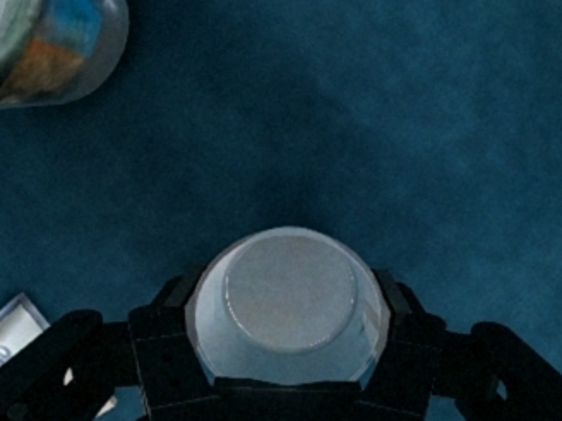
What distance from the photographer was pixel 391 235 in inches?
7.20

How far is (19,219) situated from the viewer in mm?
185

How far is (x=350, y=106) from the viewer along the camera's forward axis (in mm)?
175

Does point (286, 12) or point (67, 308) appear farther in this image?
point (67, 308)

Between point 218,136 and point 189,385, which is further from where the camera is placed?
point 218,136

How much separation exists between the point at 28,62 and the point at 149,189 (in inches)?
3.04

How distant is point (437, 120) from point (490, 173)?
0.034 m

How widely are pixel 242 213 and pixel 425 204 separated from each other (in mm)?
77

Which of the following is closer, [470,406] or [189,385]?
[189,385]

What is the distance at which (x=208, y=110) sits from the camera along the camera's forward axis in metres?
0.176

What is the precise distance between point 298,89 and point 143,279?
0.106m

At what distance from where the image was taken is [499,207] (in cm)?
18.0

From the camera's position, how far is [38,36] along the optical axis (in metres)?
0.117

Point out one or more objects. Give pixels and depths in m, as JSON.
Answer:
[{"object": "clear round cup", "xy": [266, 305], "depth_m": 0.173}]

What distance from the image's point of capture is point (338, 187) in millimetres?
180

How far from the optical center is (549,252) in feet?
0.599

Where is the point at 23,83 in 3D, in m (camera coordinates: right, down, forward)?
(-0.085, -0.044, 0.125)

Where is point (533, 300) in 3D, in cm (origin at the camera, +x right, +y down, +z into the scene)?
(12.2, 4.2, 18.6)
